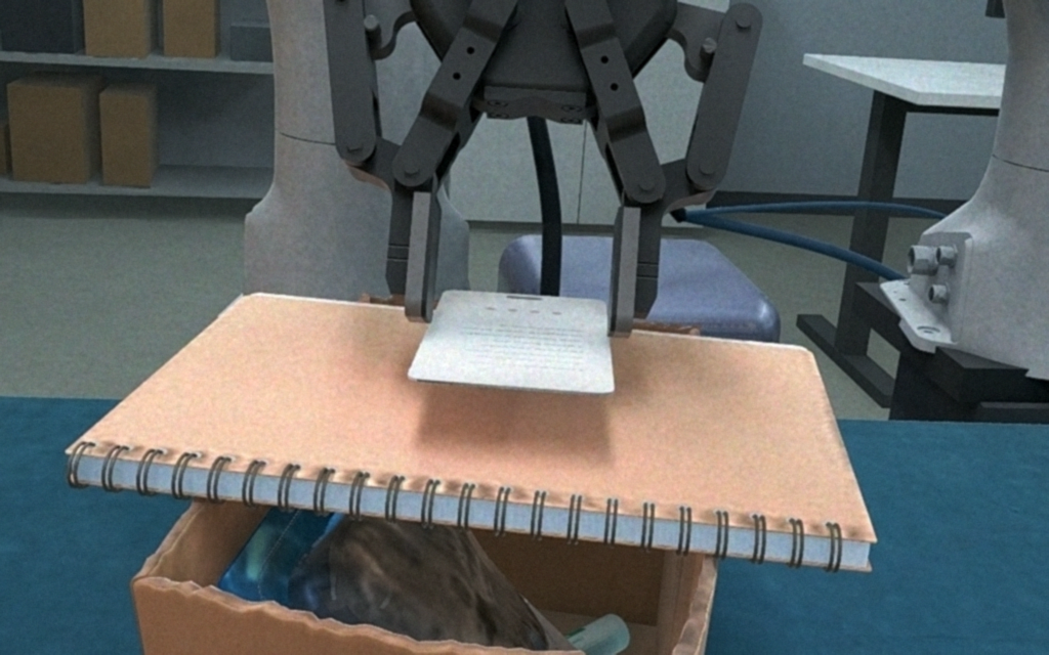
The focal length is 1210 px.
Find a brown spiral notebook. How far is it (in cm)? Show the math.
Location: (761, 446)
Edges: (140, 385), (850, 463)
Size in the image = √((850 − 140)² + (463 − 385)²) = 714 px
Real size ≈ 21.4 cm
Distance = focal length × real size / size in the image = 1210 × 21.4 / 714 = 36.3 cm
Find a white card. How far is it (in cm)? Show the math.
Location: (469, 320)
Edges: (425, 334), (610, 348)
Size in the image = √((610 − 425)² + (348 − 334)²) = 186 px
Real size ≈ 5.7 cm
Distance = focal length × real size / size in the image = 1210 × 5.7 / 186 = 37.1 cm
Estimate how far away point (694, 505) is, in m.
0.317
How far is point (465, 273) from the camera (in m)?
0.813
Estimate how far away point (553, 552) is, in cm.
52.9
